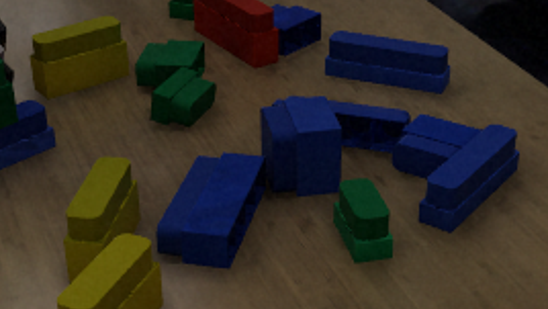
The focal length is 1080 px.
The scene depth at the red block near 238,31 is 115.9 cm.
Between the spot at pixel 367,74 and the large blue block near 203,209, the one lying at greater depth is the spot at pixel 367,74.
Of the spot at pixel 107,80 and the yellow block near 101,297, the more distant from the viewpoint is the spot at pixel 107,80.
As the crow flies, the yellow block near 101,297 to the large blue block near 203,209 is 16.4 cm.
The depth of the spot at pixel 82,197 is 81.4 cm.
Measured from the camera, the spot at pixel 1,183 is 94.9 cm away.
From the viewpoint of this photo, the spot at pixel 138,43 is 121.2 cm away.
The camera is separated from the spot at pixel 154,129 by 103.3 cm.
